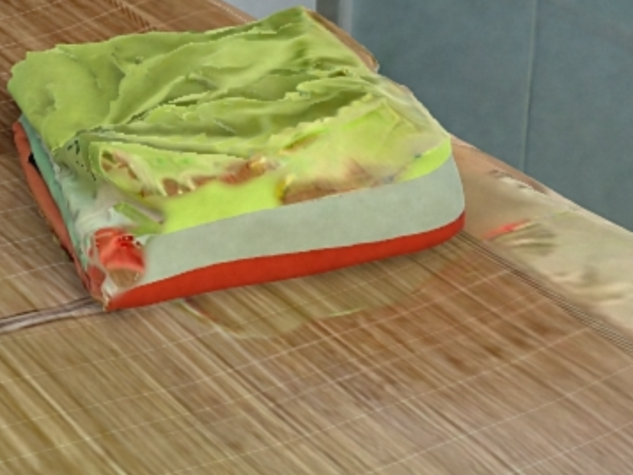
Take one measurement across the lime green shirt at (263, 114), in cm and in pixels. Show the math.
Real size ≈ 31.0 cm
Opposite edges: (49, 149), (411, 90)
Size in the image = √((411 - 49)² + (149 - 90)²) = 367 px
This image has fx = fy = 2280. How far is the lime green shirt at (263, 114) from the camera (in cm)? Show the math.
Depth = focal length · real size / size in the image = 2280 · 31.0 / 367 = 192.6 cm
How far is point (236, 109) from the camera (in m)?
1.86
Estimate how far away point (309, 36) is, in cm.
203.6
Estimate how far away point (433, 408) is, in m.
1.64
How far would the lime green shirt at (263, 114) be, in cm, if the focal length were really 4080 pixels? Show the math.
Depth = focal length · real size / size in the image = 4080 · 31.0 / 367 = 344.6 cm
